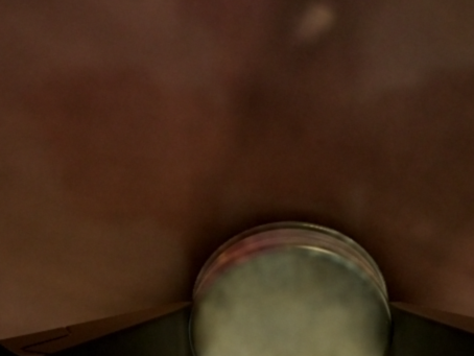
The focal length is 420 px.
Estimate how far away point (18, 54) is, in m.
0.082
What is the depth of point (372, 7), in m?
0.079
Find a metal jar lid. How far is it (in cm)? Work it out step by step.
Pixel: (309, 288)
Edges: (188, 317), (392, 317)
Apparent size = 392 - 188 = 204 px
Physical size: about 4.1 cm
Distance from the camera = focal length * physical size / apparent size = 420 * 4.1 / 204 = 8.4 cm
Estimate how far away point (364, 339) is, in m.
0.088
